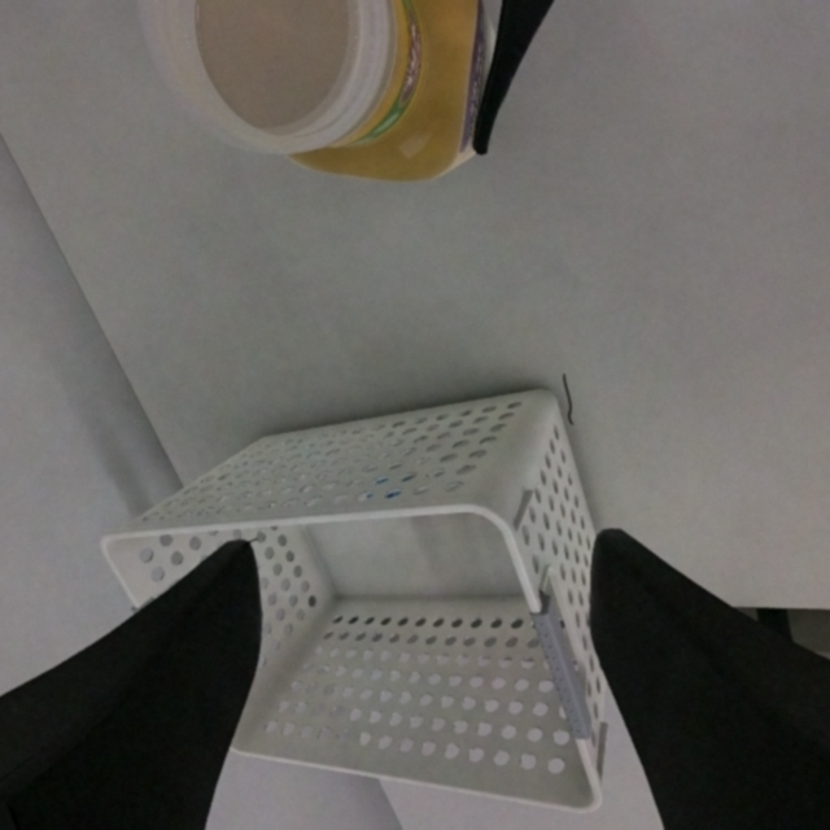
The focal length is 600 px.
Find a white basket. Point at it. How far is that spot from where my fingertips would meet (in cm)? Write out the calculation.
Where the fingertips would meet: at (425, 575), depth ≈ 11.6 cm
White basket: at (476, 505), depth ≈ 22.7 cm
Forward = object depth - fingertip depth = 22.7 - 11.6 = 11.1 cm
Right of the fingertips ≈ 1.8 cm
Down from the fingertips ≈ 0.3 cm
Total distance = √(forward² + right² + down²) = √(11.1² + 1.8² + 0.3²) = 11.2 cm
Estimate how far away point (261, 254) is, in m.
0.382
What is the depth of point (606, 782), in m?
0.475
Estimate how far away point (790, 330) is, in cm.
28.7
